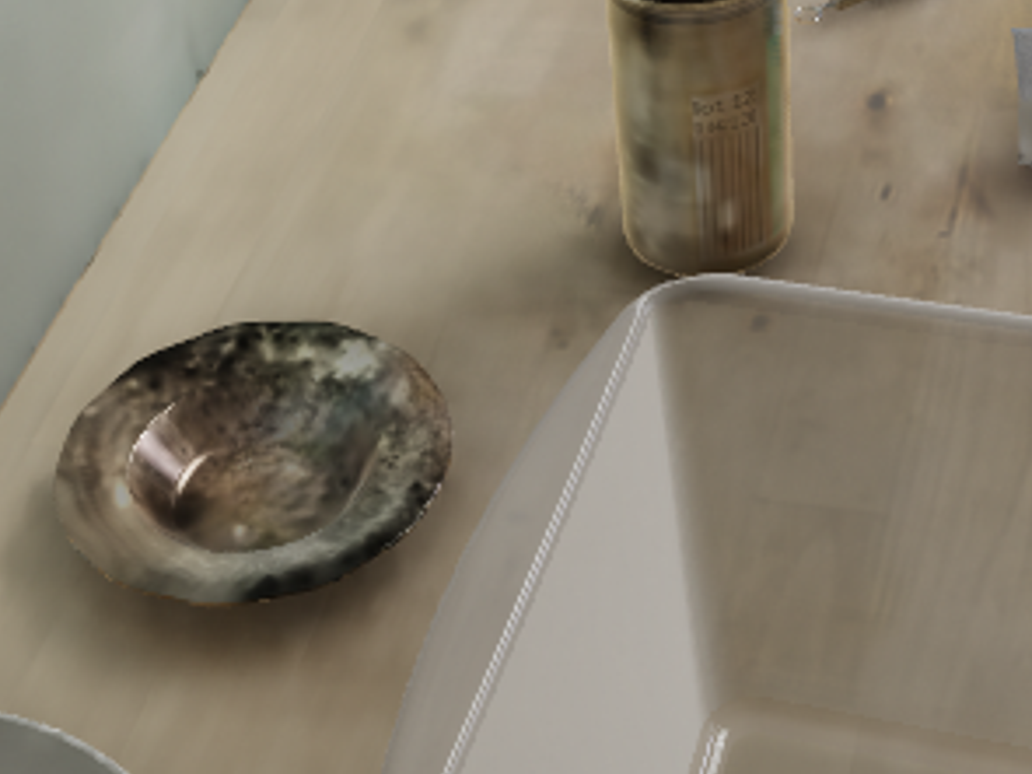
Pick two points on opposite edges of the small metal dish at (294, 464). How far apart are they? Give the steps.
Physical size ≈ 10.4 cm
Opposite edges: (56, 464), (450, 464)
Apparent size = 450 - 56 = 394 px
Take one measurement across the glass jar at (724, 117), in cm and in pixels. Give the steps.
Physical size ≈ 4.6 cm
Opposite edges: (616, 124), (789, 114)
Apparent size = sqrt((789 - 616)^2 + (124 - 114)^2) = 173 px
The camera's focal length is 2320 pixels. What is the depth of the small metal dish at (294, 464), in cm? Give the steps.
Distance from the camera = focal length * physical size / apparent size = 2320 * 10.4 / 394 = 61.2 cm
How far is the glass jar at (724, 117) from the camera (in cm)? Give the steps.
Distance from the camera = focal length * physical size / apparent size = 2320 * 4.6 / 173 = 61.7 cm
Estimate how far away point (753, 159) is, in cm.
62.6
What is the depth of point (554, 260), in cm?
67.0
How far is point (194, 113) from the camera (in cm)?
75.3
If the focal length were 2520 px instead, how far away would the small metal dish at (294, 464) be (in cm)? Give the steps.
Distance from the camera = focal length * physical size / apparent size = 2520 * 10.4 / 394 = 66.5 cm
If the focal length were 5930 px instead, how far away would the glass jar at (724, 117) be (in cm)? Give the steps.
Distance from the camera = focal length * physical size / apparent size = 5930 * 4.6 / 173 = 157.7 cm
